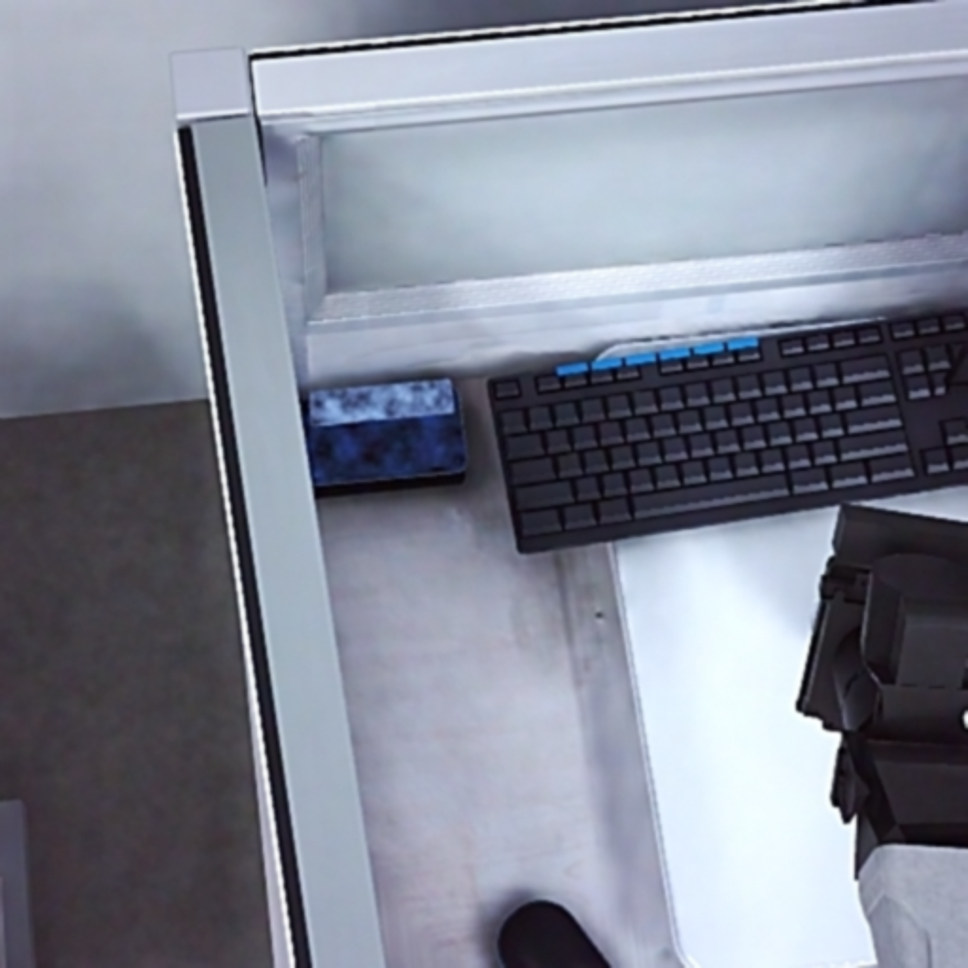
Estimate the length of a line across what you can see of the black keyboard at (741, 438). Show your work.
Real size ≈ 13.1 cm
Edge pixels: (726, 342), (754, 519)
Size in pixels = √((754 - 726)² + (519 - 342)²) = 179 px
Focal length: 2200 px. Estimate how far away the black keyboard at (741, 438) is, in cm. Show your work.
Depth = focal length × real size / size in pixels = 2200 × 13.1 / 179 = 161.0 cm
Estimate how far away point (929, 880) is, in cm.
107.4
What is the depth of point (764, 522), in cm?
153.0
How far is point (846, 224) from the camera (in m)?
1.46
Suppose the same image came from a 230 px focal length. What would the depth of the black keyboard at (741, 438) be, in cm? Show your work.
Depth = focal length × real size / size in pixels = 230 × 13.1 / 179 = 16.8 cm
